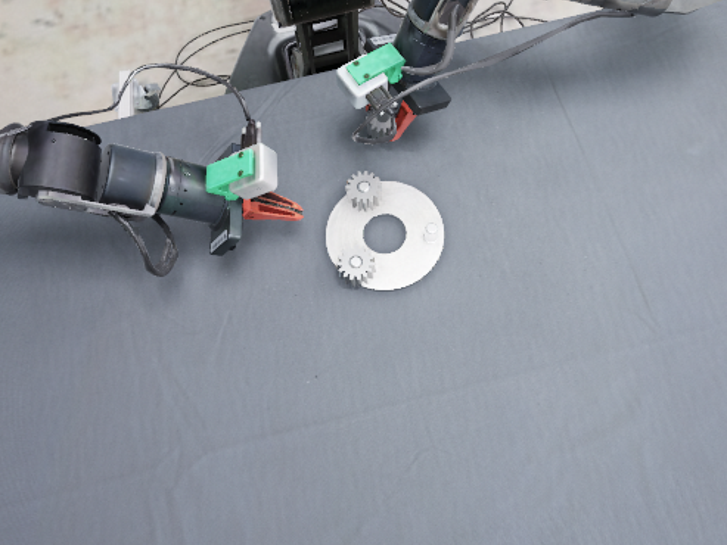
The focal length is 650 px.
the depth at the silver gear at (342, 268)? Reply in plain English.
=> About 28.2 inches from the camera.
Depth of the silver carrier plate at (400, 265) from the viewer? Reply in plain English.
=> 29.1 inches, roughly.
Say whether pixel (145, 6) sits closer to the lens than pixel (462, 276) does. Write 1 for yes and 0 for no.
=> 0
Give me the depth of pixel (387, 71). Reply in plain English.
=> About 27.0 inches.
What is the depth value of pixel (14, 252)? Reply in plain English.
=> The depth is 30.9 inches.
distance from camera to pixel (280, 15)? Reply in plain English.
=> 42.8 inches or so.
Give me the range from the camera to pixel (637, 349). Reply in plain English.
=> That's 27.5 inches.
